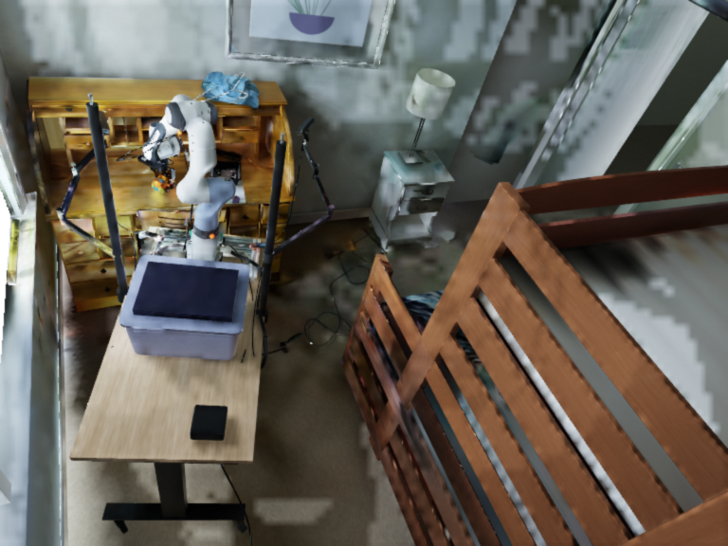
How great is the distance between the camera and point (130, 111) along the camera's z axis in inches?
99.22

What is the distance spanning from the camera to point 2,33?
2320 mm

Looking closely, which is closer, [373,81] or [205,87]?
[205,87]

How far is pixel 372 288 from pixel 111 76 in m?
1.768

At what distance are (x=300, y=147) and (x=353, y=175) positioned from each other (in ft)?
1.737

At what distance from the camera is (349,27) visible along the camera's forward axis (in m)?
2.887

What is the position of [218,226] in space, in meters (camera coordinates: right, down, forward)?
(-0.690, -0.222, 2.371)

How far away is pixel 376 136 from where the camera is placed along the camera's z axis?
3.598m

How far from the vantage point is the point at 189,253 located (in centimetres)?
238.6

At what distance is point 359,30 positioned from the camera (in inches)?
115.21

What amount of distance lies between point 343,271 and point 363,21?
1648 mm

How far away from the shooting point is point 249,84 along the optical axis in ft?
8.941

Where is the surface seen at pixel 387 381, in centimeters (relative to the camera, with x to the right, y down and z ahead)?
(11.5, 53.9, 248.4)

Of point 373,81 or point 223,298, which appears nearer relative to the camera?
point 223,298

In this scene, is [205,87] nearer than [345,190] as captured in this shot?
Yes

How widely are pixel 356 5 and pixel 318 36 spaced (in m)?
0.274

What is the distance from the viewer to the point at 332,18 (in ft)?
9.237

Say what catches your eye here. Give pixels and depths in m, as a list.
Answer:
- lamp (423,105): 3.205 m
- bedside drawer (409,208): 3.621 m
- dark rectangular slab (166,288): 1.953 m
- blue cloth (225,81): 2.670 m
